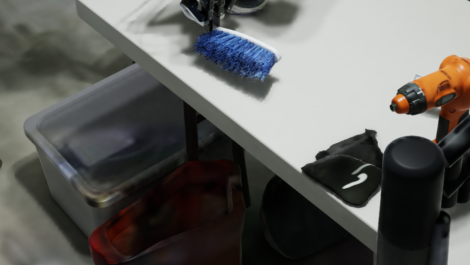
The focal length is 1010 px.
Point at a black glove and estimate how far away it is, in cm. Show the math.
Location: (352, 186)
Endpoints: (323, 158), (373, 192)
Span in the image = √((373 − 323)² + (192 − 158)²) = 60 px
Real span ≈ 10.6 cm
Depth = focal length × real span / span in the image = 1010 × 10.6 / 60 = 178.4 cm
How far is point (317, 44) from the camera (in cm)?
202.8
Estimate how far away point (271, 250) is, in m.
2.73
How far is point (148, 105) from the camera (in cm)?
283.7
